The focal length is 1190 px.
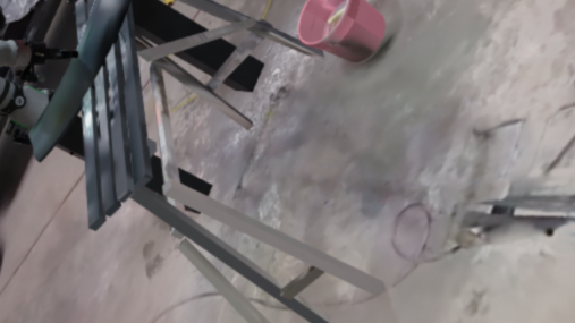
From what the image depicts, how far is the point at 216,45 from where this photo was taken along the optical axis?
191.42 inches

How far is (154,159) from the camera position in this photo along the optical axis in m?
4.749

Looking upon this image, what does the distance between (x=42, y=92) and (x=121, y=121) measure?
90.8 cm

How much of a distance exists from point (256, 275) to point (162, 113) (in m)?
0.816

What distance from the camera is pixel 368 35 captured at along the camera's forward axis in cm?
438.6

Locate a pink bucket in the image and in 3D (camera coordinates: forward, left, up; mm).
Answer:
(363, 41), at (4387, -281, 445)

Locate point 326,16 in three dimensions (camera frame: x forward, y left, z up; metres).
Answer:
(4.550, -0.148, 0.558)

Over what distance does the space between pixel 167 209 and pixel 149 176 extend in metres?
0.303

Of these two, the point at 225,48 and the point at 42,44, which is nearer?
the point at 42,44

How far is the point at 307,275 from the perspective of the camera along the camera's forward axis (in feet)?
12.473

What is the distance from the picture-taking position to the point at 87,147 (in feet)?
12.321

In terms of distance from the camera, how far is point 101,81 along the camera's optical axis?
12.761 feet

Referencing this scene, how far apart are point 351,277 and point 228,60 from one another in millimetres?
1250

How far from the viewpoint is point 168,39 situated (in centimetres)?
473.3

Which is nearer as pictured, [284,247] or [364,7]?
[284,247]

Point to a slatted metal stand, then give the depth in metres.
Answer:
(123, 65), 3.821 metres

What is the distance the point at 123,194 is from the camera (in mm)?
3453

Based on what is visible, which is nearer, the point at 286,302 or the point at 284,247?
the point at 284,247

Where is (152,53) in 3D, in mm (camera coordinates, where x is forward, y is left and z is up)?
(3792, 433, 346)
